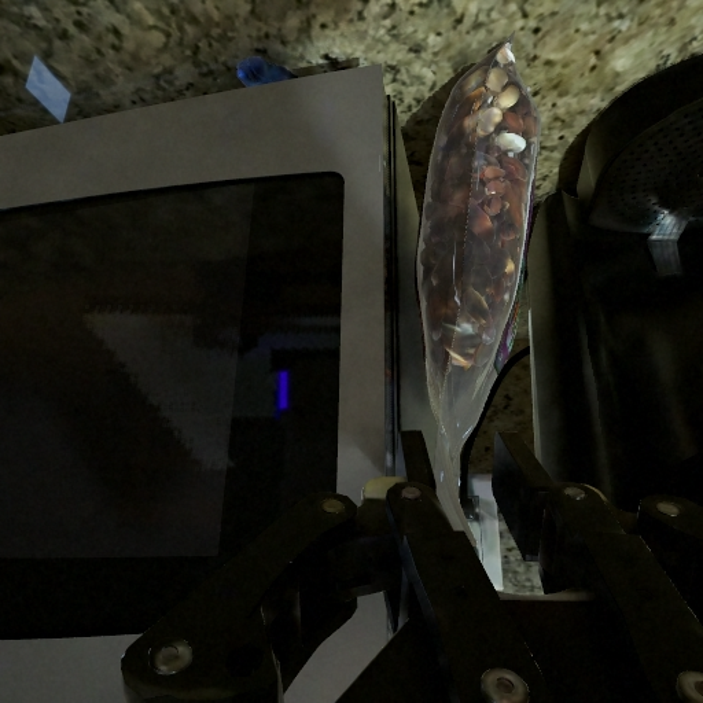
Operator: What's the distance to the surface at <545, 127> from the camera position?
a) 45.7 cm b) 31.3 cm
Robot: b)
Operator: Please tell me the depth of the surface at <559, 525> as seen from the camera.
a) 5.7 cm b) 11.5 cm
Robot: b)
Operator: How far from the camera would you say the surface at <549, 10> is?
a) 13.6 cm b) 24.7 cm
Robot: b)
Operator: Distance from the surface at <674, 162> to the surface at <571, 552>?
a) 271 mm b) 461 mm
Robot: a)
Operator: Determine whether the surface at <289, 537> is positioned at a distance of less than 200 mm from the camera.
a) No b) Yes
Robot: b)
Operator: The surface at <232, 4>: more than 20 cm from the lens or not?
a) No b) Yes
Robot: b)
